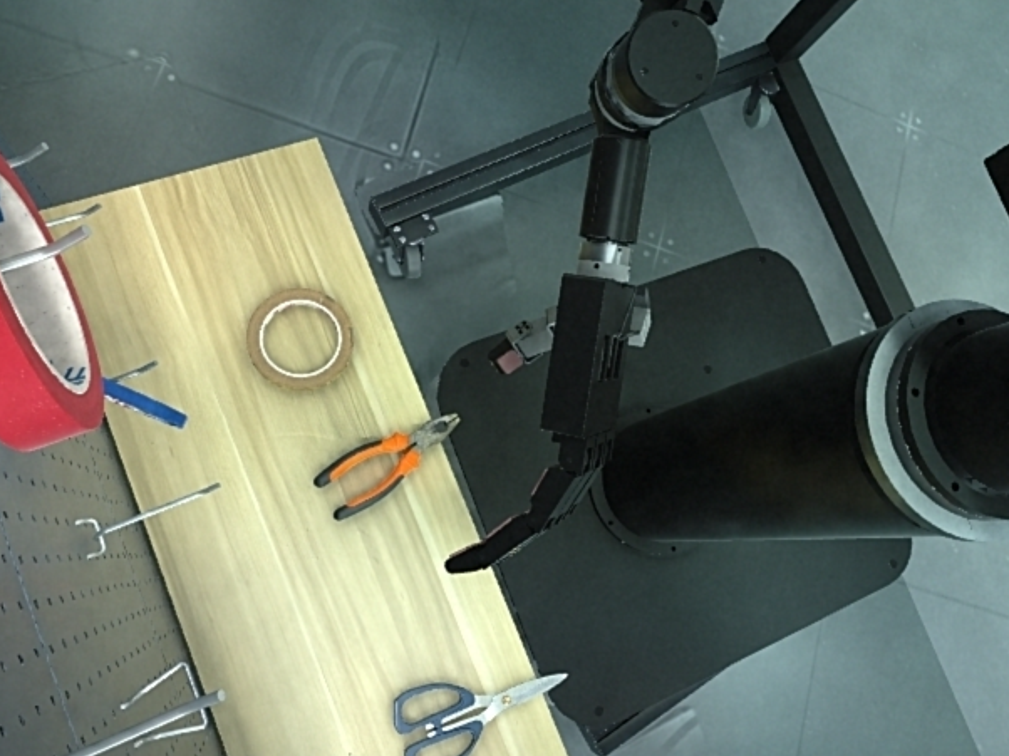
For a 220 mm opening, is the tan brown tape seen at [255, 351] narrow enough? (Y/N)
Y
